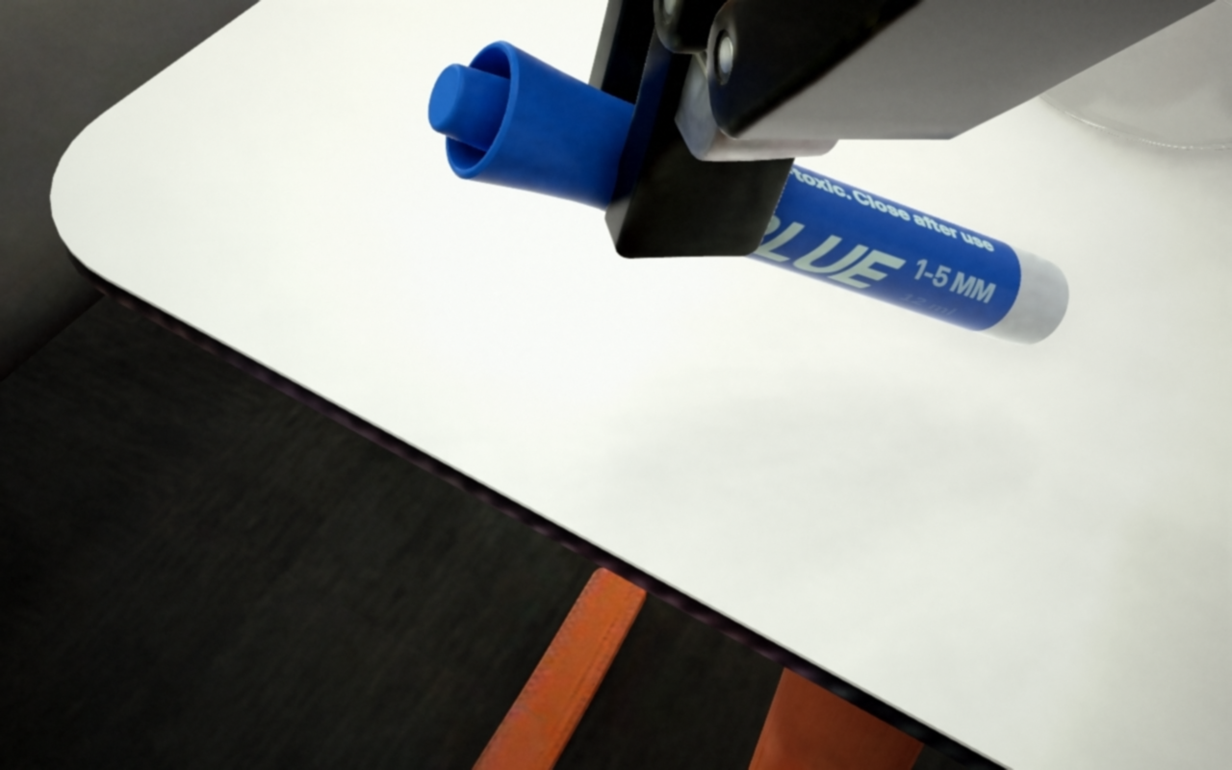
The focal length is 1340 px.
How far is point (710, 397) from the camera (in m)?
0.267
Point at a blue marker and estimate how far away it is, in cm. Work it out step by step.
Location: (937, 253)
Endpoints: (897, 306), (928, 213)
Size in the image = sqrt((928 - 897)^2 + (306 - 213)^2) = 98 px
Actual size: about 1.6 cm
Depth = focal length * actual size / size in the image = 1340 * 1.6 / 98 = 21.9 cm
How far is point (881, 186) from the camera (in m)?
0.313
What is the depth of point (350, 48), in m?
0.338
